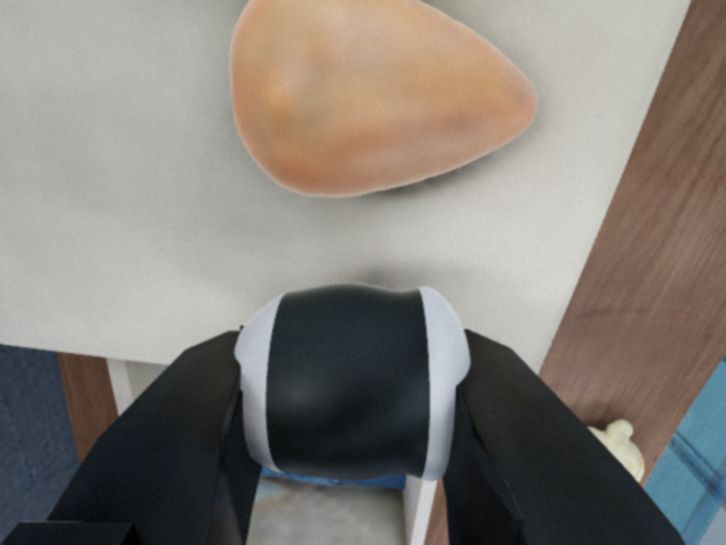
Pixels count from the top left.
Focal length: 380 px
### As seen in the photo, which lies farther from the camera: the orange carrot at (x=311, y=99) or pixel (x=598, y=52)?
It would be pixel (x=598, y=52).

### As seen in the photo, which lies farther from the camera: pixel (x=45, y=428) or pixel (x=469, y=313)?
It would be pixel (x=45, y=428).

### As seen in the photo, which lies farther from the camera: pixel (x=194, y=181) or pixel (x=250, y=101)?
It would be pixel (x=194, y=181).

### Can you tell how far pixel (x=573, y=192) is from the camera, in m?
Around 0.085 m.

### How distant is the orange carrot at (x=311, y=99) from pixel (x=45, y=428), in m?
It's about 0.286 m.

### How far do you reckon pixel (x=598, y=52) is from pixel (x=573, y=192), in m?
roughly 0.027 m

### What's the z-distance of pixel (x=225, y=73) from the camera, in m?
About 0.077 m from the camera.

